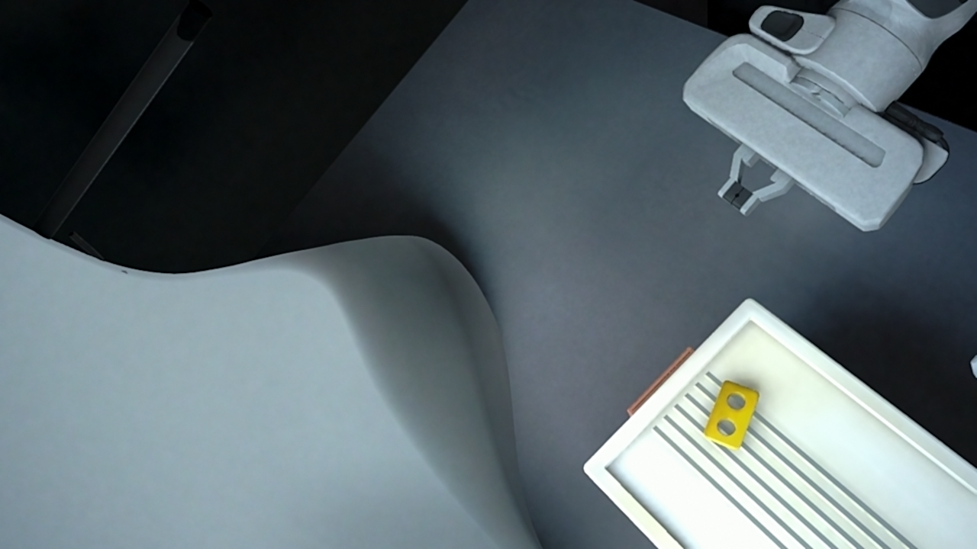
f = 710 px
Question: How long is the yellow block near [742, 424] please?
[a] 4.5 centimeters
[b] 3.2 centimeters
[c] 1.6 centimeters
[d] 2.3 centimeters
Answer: [a]

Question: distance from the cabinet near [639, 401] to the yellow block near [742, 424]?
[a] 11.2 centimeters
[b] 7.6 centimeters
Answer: [b]

